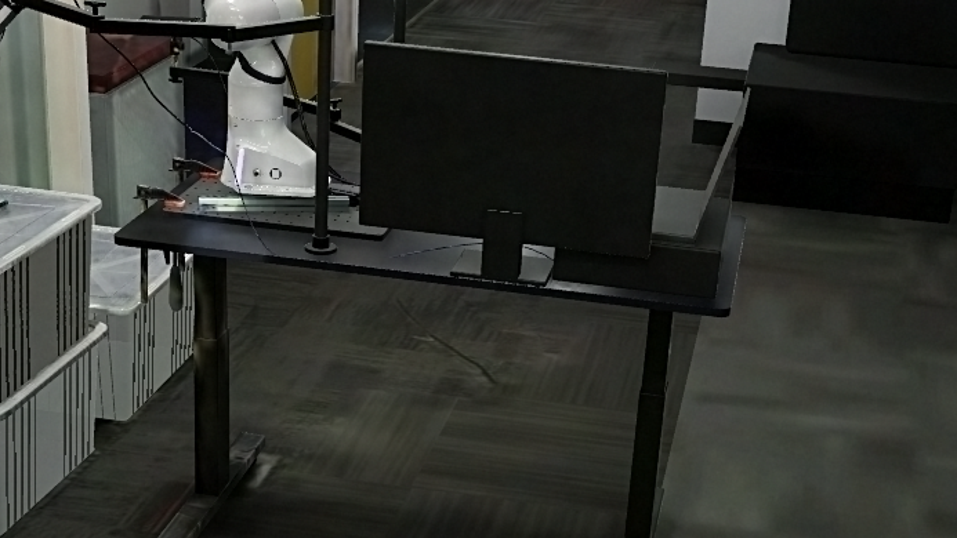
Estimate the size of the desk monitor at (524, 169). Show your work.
Actual span ≈ 55.0 cm
Edge pixels: (360, 153), (657, 183)
Span in the image = √((657 - 360)² + (183 - 153)²) = 299 px
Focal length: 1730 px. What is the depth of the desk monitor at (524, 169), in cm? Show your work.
Depth = focal length × actual span / span in the image = 1730 × 55.0 / 299 = 318.2 cm
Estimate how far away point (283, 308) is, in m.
5.130
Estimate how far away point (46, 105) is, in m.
4.705
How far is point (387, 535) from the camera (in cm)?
388.4
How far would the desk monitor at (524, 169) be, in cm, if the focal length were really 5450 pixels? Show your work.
Depth = focal length × actual span / span in the image = 5450 × 55.0 / 299 = 1002.5 cm
